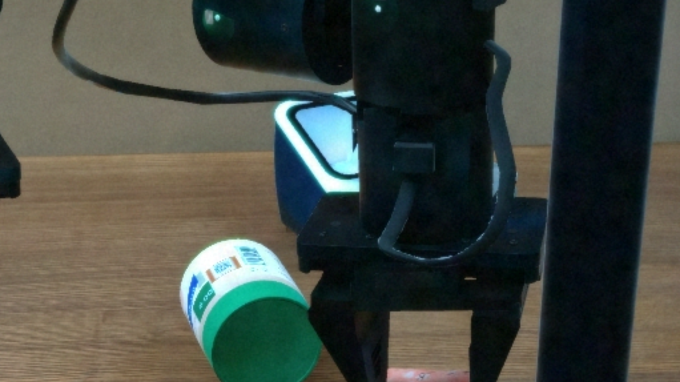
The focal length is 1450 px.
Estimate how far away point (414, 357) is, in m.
0.872
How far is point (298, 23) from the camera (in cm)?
58.2
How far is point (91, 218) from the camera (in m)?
1.050
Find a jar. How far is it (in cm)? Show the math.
Location: (205, 289)
Edges: (183, 313), (277, 258)
Size in pixels = √((277 − 183)² + (313 − 258)²) = 109 px
Actual size ≈ 6.4 cm
Depth = focal length × actual size ÷ size in pixels = 1450 × 6.4 ÷ 109 = 85.1 cm
